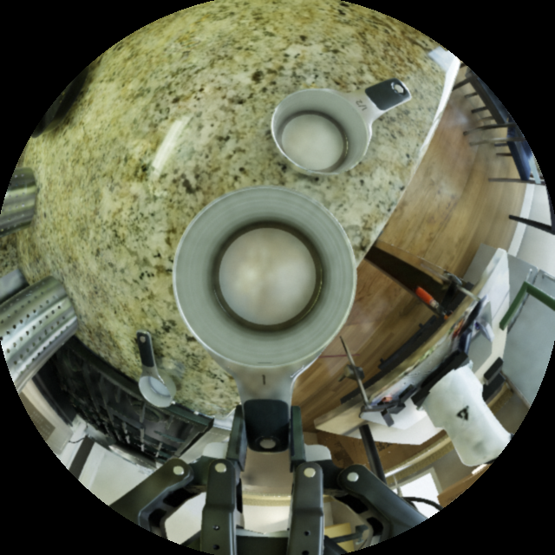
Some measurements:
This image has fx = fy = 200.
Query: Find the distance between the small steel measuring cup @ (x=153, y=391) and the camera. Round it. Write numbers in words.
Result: Twenty-four centimetres.
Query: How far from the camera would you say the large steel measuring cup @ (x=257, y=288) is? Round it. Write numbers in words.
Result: Thirteen centimetres.
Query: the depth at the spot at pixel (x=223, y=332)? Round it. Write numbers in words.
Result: Eleven centimetres.
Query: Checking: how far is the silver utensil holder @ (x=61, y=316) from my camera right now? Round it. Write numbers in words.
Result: Seventeen centimetres.
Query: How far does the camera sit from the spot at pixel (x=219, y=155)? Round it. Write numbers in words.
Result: Fourteen centimetres.
